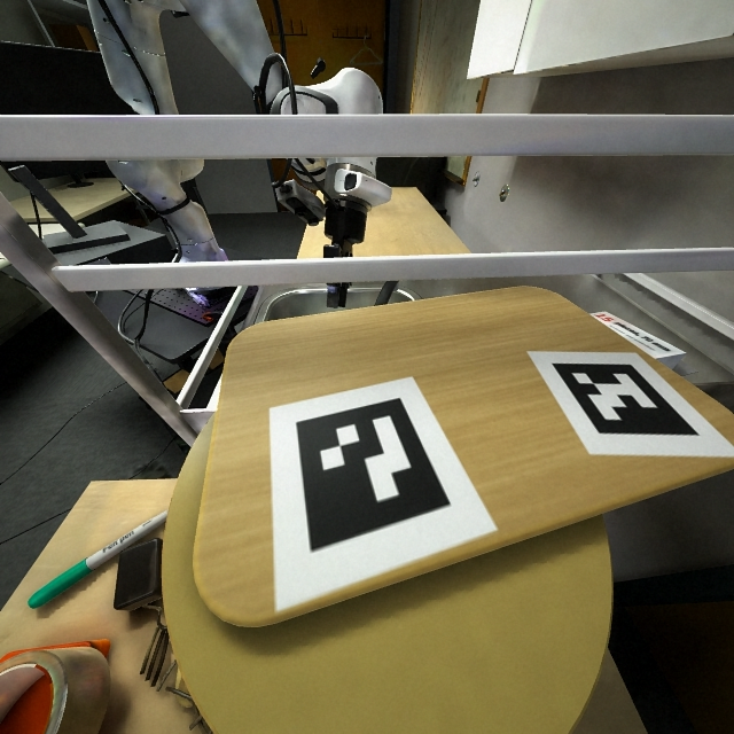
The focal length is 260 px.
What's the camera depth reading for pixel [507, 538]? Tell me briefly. Approximately 8.8cm.
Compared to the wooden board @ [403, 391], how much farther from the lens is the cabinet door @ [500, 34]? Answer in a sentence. Depth difference is 68.8cm.
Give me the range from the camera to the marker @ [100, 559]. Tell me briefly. 30.7cm or so.
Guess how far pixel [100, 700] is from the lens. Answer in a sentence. The camera is 21.9cm from pixel [100, 700].
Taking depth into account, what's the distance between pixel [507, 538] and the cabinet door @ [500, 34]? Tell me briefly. About 137.9cm.
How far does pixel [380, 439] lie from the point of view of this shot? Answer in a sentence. It's 11.3cm away.
